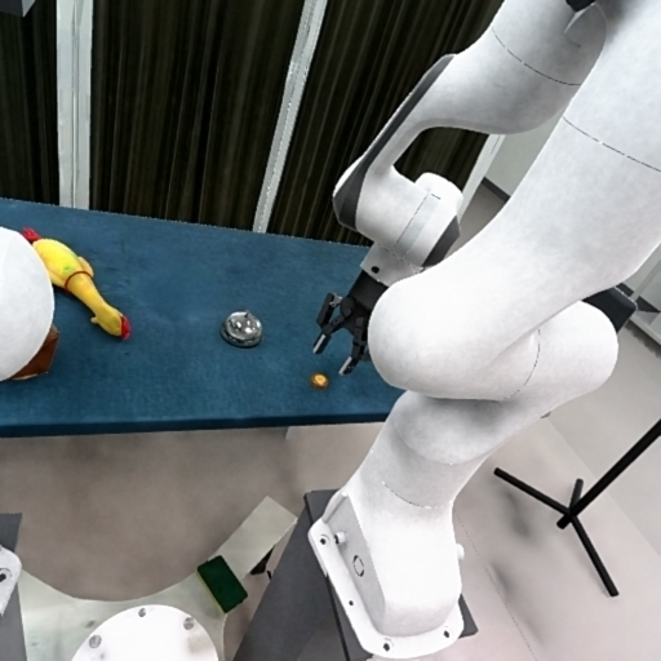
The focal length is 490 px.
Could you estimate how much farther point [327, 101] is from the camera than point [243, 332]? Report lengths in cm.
37.8 cm
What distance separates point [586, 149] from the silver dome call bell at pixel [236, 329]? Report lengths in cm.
64.7 cm
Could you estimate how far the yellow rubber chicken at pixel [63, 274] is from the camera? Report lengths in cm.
81.8 cm
